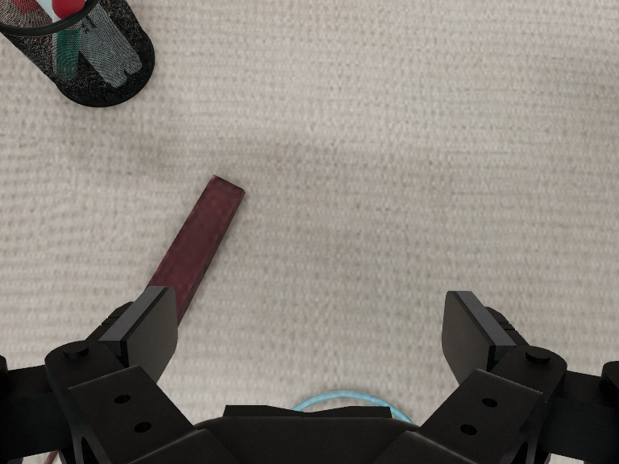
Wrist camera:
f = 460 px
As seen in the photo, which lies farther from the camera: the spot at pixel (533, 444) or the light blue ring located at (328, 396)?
the light blue ring located at (328, 396)
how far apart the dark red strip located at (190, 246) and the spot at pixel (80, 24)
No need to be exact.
0.16m
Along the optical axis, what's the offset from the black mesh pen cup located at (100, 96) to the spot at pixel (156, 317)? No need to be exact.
-0.25m
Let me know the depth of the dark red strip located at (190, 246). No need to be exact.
0.35m
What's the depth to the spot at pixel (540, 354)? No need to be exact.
0.10m
